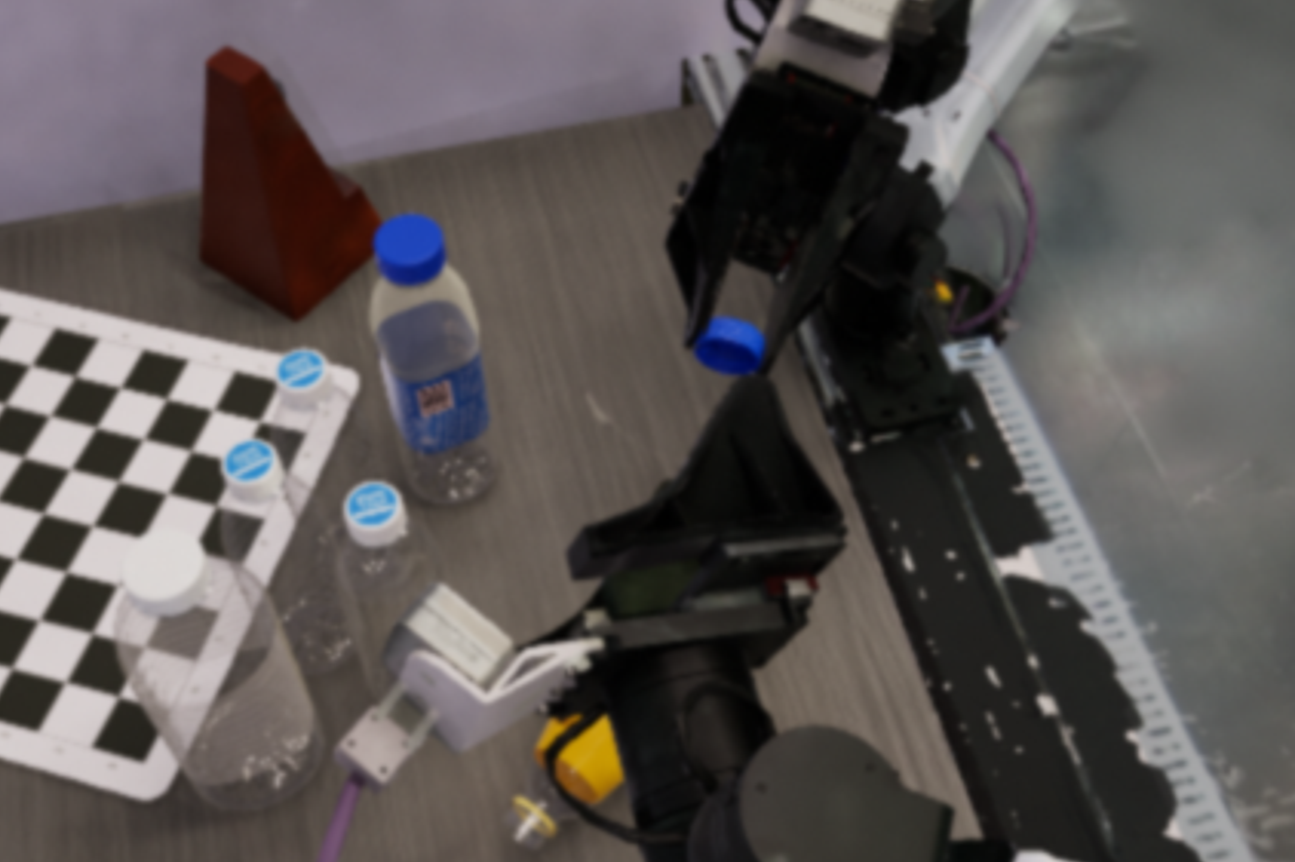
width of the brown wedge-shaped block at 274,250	0.152 meters
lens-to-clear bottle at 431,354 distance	0.878 meters
